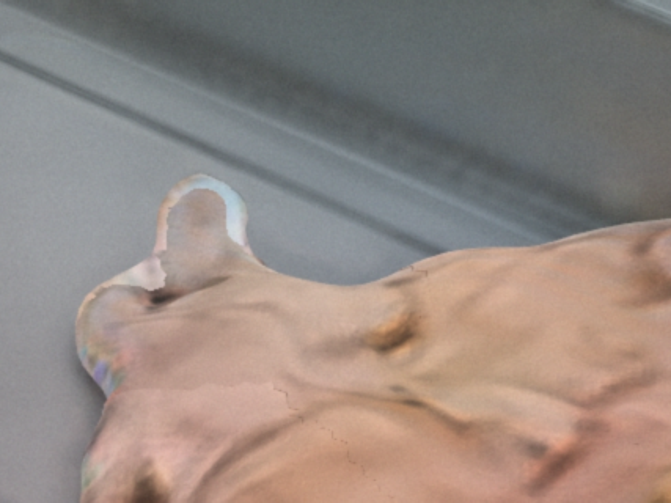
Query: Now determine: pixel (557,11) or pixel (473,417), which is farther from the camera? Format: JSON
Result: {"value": "pixel (557,11)"}
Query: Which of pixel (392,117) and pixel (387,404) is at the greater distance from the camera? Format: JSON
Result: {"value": "pixel (392,117)"}
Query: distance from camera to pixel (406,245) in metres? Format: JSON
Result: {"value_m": 0.525}
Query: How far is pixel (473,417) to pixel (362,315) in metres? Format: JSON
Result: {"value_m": 0.041}
